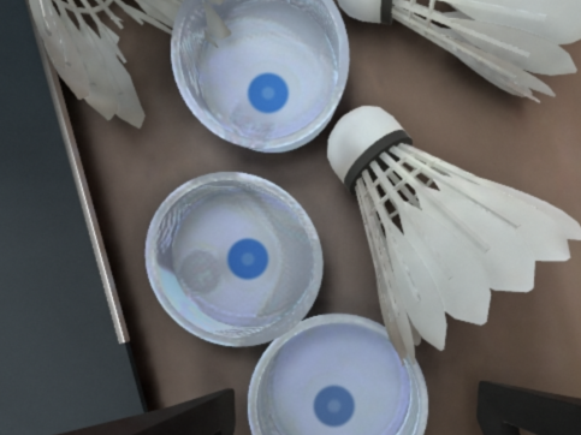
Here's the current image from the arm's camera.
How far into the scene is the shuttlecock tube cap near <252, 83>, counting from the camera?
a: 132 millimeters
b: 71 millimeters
a
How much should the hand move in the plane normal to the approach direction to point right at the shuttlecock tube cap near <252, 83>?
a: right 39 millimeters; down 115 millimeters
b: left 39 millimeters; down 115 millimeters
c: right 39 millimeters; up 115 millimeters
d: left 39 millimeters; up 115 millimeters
d
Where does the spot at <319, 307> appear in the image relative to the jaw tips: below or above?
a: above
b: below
a
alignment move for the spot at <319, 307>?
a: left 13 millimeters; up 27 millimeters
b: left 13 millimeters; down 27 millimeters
a
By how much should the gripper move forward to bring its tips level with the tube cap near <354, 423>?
15 millimeters
